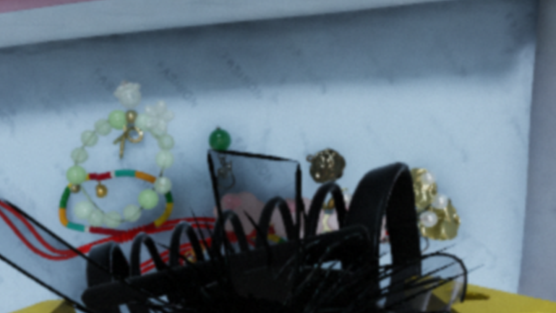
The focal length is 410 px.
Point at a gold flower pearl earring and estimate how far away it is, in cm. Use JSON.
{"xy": [448, 229], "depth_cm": 16.8}
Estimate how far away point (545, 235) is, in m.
0.168
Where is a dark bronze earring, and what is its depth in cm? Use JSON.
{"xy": [321, 167], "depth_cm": 16.9}
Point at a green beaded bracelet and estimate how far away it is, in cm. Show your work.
Pixel: (151, 119)
Edge pixels: (113, 110), (136, 220)
Size in pixels = sqrt((136 - 113)^2 + (220 - 110)^2) = 112 px
Actual size ≈ 4.6 cm
Distance = focal length * actual size / size in pixels = 410 * 4.6 / 112 = 16.8 cm
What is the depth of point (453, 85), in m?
0.164
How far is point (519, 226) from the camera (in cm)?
17.7
